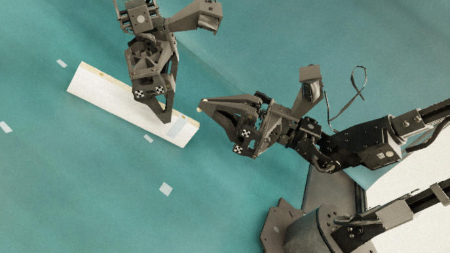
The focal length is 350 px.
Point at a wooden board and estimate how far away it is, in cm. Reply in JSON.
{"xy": [133, 112], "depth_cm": 59.5}
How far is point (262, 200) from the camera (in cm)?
64.9
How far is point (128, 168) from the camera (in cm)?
52.6
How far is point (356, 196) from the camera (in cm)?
89.6
